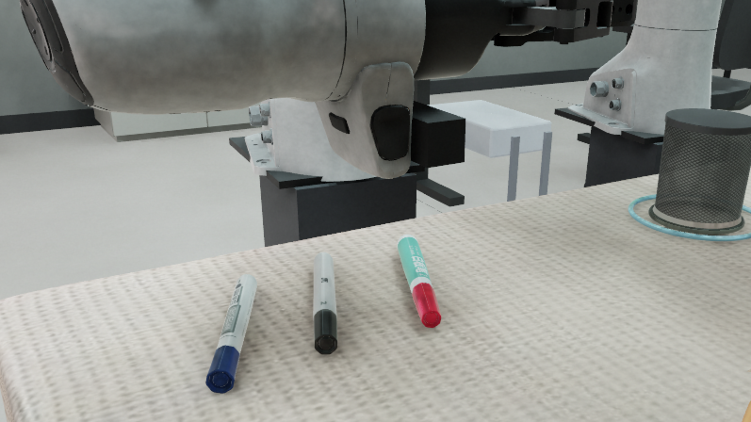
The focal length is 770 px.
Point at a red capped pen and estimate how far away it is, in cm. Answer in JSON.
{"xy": [412, 267], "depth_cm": 57.6}
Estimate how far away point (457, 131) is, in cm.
42.8
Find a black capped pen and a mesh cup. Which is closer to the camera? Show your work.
Black capped pen: at (322, 284), depth ≈ 54.5 cm
Mesh cup: at (700, 193), depth ≈ 69.7 cm
Depths: 54.5 < 69.7
Closer: black capped pen
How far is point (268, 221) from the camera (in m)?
0.921
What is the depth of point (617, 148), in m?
1.095
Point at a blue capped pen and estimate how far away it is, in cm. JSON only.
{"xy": [237, 300], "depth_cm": 51.8}
